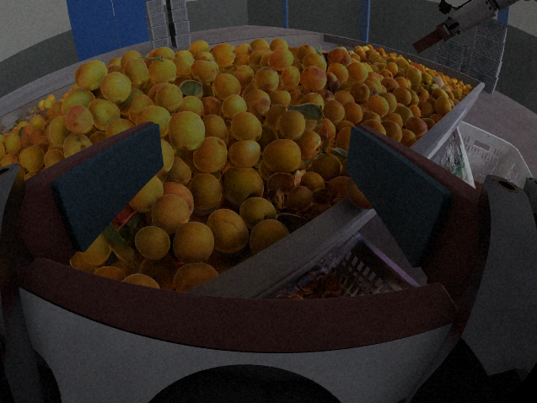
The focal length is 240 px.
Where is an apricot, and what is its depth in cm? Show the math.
Pixel: (220, 222)
Endpoints: (221, 209), (234, 251)
Apparent size = √((234 − 221)² + (251 − 209)²) = 44 px
Physical size ≈ 4.0 cm
Depth = focal length × physical size ÷ apparent size = 240 × 4.0 ÷ 44 = 21.8 cm
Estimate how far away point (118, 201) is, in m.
0.067
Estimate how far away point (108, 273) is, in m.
0.171
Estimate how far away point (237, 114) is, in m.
0.265
